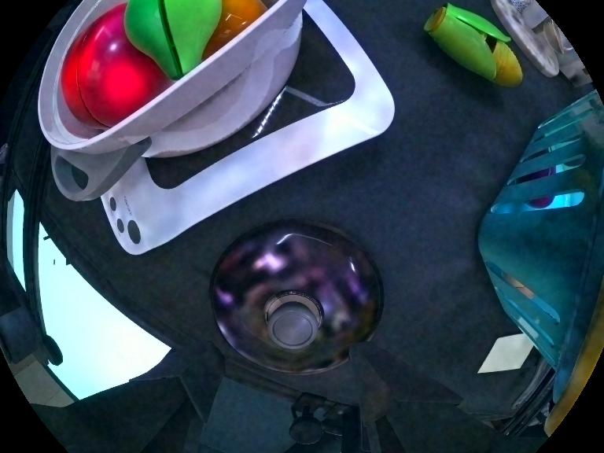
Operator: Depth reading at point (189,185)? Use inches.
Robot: Around 4in.
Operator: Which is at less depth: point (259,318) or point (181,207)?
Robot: Point (181,207).
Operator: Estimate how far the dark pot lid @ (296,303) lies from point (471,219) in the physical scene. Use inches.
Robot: Around 5in.
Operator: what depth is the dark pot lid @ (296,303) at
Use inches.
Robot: Around 5in.
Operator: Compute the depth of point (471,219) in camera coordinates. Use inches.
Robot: Around 5in.
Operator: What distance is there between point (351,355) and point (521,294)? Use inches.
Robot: Around 5in.
